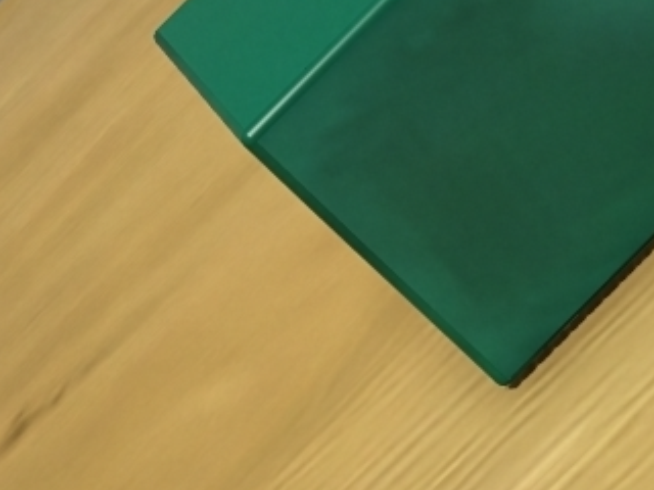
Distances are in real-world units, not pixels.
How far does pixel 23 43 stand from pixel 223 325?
8.83 inches

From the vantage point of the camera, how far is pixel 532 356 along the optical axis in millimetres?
183

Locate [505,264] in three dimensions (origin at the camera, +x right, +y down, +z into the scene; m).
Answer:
(0.022, 0.002, 0.177)

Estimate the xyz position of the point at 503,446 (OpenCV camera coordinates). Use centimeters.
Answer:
(2.2, 2.5, 17.9)

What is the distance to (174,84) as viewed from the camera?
33.7cm

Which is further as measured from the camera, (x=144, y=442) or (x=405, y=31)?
(x=144, y=442)

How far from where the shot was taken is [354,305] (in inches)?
8.81

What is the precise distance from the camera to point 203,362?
0.801 ft

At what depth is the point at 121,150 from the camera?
333 millimetres

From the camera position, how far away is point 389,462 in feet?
0.633

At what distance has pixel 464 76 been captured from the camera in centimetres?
16.6

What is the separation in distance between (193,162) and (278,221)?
0.158ft

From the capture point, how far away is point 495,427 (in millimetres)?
183

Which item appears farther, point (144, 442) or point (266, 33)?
point (144, 442)

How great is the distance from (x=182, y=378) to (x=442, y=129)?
9.3 cm
